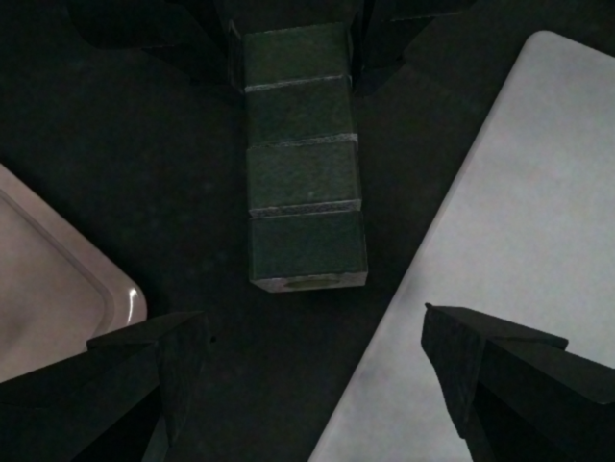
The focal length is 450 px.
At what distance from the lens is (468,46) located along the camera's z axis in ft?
0.724

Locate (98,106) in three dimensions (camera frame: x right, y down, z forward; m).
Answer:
(-0.105, -0.062, 0.226)

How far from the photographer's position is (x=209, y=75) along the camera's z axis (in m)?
0.143

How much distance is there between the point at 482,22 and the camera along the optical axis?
0.732 ft

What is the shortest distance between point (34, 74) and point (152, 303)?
137 millimetres

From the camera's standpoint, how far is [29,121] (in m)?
0.227

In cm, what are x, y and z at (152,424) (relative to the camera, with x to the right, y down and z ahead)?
(-2.9, 3.6, 8.4)

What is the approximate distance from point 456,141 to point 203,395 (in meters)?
0.161

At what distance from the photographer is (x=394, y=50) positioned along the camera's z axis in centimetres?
13.5

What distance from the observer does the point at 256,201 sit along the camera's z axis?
145 millimetres

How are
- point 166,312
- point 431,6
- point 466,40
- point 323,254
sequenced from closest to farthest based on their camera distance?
point 431,6, point 323,254, point 166,312, point 466,40

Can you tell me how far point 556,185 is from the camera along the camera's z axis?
0.648ft

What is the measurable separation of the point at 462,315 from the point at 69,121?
21.3cm

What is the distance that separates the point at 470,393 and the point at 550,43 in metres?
0.194

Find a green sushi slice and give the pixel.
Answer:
[302,57]

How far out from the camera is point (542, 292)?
188 millimetres

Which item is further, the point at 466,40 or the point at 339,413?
the point at 466,40

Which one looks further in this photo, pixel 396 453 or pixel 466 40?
pixel 466 40
